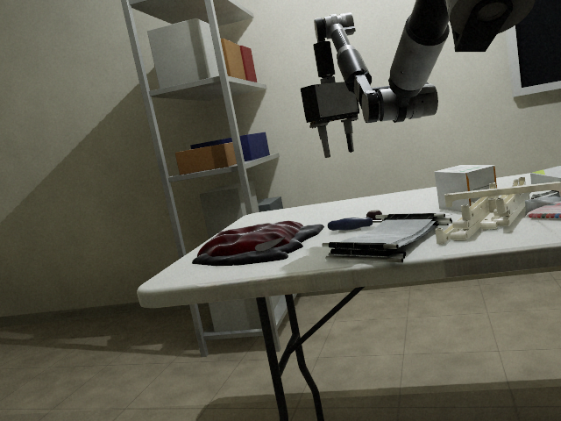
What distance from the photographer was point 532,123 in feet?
8.562

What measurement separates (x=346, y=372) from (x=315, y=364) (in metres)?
0.179

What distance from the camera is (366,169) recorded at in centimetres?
287.0

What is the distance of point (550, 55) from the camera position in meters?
2.508

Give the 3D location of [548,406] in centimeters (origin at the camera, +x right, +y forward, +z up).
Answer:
(91.0, 158.3, -66.6)

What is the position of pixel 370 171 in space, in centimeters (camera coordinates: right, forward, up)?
(54.6, 286.8, 23.7)

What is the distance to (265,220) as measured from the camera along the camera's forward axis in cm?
166.1

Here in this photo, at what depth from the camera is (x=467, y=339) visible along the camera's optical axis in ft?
7.007

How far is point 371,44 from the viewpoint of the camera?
2.727 meters

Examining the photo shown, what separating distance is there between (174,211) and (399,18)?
164.3 centimetres

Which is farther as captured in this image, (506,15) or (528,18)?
(528,18)

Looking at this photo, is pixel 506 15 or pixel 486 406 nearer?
pixel 506 15

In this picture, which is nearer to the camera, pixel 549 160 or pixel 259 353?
pixel 259 353

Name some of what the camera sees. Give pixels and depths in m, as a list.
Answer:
- blue handled screwdriver (361, 222): 1.242 m
- grey fabric panel (387, 231): 1.091 m
- dark red bag (257, 243): 1.186 m

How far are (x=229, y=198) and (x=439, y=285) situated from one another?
1388mm

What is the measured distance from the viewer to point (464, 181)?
119.0cm

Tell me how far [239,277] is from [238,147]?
4.243 feet

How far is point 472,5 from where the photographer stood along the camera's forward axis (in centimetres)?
47.9
